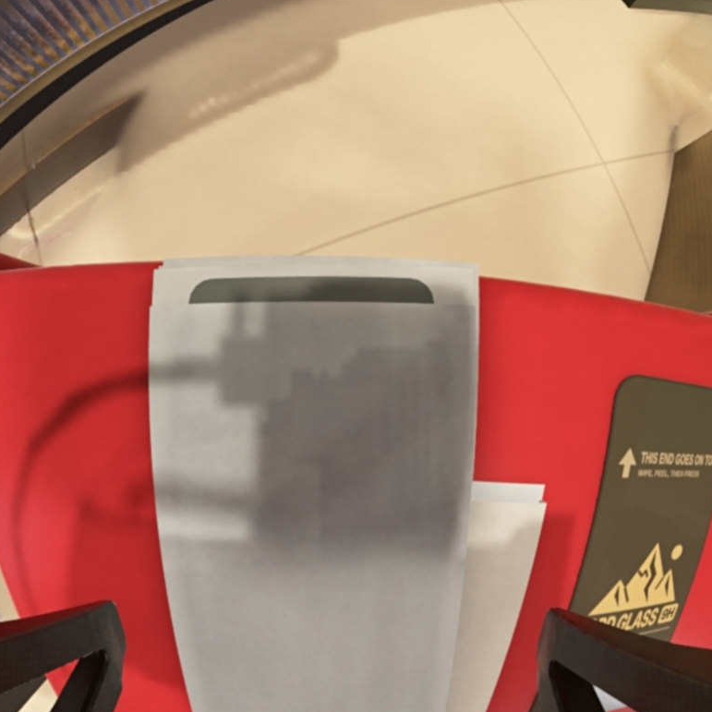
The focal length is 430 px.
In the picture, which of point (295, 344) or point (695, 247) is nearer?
point (295, 344)

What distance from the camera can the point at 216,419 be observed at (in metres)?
0.101

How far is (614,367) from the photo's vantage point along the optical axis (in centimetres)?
12.3

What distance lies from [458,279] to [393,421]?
40mm

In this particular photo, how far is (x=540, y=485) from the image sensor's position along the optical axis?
120mm

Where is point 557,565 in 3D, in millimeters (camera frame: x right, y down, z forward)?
(68, 69, 121)

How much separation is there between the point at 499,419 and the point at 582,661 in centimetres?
7.5

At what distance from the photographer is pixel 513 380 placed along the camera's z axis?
0.121 metres

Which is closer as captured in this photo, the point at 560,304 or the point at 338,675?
the point at 338,675

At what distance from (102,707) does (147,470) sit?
0.234ft

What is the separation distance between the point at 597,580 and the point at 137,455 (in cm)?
16.0

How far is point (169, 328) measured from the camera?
10.2cm

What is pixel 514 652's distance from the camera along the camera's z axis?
0.119 m

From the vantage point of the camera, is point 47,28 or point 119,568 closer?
point 119,568

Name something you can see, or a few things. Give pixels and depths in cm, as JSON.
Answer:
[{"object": "lilac plastic basket", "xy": [45, 37], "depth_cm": 22.5}, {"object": "dark screen protector", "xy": [616, 587], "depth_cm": 12.0}]

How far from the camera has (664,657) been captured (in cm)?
4.0

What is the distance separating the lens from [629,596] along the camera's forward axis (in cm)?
12.1

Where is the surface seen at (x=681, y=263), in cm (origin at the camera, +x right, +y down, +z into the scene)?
(33.7, -10.2, 35.1)
